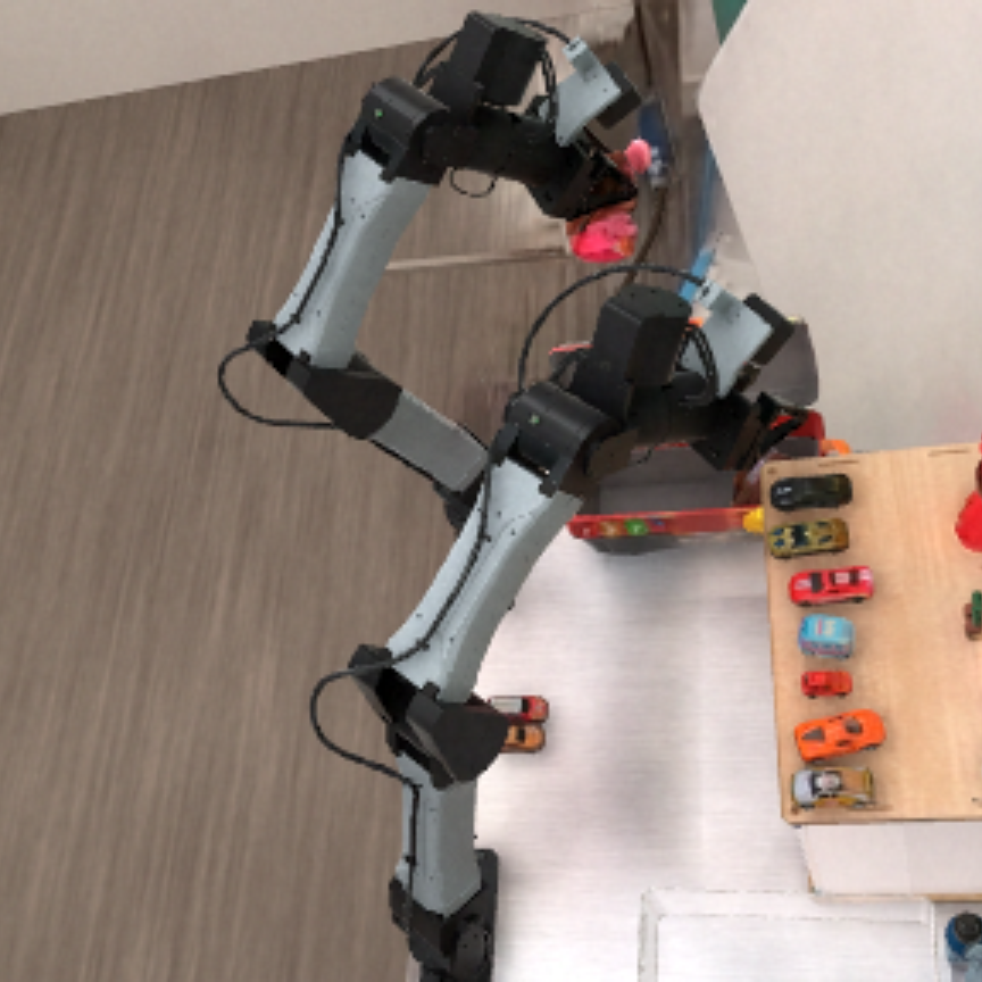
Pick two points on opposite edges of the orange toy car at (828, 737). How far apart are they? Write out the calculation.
True span: about 6.8 cm
Edges: (798, 745), (882, 724)
Span in pixels = sqrt((882 - 798)^2 + (745 - 724)^2) = 87 px
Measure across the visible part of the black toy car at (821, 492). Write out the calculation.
True span: about 6.8 cm
Edges: (770, 492), (851, 492)
Span in pixels = 851 - 770 = 81 px
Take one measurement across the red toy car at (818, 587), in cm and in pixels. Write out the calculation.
True span: about 6.8 cm
Edges: (788, 590), (872, 582)
Span in pixels = sqrt((872 - 788)^2 + (590 - 582)^2) = 84 px
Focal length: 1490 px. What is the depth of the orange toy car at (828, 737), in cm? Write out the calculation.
Distance from the camera = focal length * true span / span in pixels = 1490 * 6.8 / 87 = 116.5 cm
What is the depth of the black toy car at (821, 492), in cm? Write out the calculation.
Distance from the camera = focal length * true span / span in pixels = 1490 * 6.8 / 81 = 125.1 cm
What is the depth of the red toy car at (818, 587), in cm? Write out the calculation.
Distance from the camera = focal length * true span / span in pixels = 1490 * 6.8 / 84 = 120.6 cm
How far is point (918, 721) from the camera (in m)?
1.178
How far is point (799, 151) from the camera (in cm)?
222.4
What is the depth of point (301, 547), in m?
2.590
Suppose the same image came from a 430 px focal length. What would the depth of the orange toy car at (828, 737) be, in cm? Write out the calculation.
Distance from the camera = focal length * true span / span in pixels = 430 * 6.8 / 87 = 33.6 cm
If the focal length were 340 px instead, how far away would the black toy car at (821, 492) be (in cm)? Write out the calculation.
Distance from the camera = focal length * true span / span in pixels = 340 * 6.8 / 81 = 28.5 cm
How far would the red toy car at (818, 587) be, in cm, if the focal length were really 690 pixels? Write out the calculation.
Distance from the camera = focal length * true span / span in pixels = 690 * 6.8 / 84 = 55.9 cm
